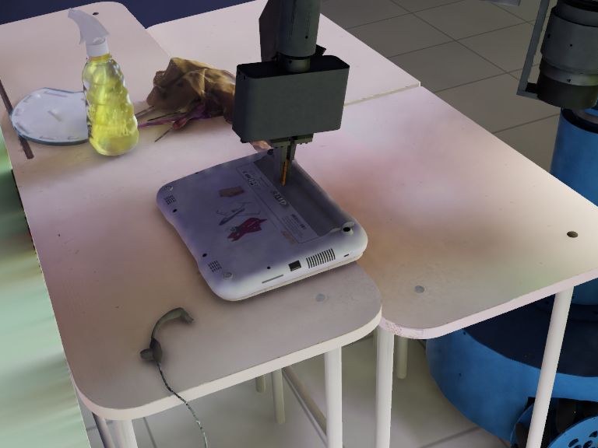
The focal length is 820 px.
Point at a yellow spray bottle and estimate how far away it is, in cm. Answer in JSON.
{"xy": [101, 105], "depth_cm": 124.6}
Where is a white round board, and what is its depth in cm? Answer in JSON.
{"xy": [36, 119], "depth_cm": 141.4}
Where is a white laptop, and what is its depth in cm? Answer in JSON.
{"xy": [231, 213], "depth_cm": 108.1}
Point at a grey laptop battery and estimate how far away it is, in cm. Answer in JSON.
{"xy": [306, 190], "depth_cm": 109.3}
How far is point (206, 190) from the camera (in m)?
1.132
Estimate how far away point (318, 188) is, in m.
1.088
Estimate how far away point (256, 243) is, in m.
1.023
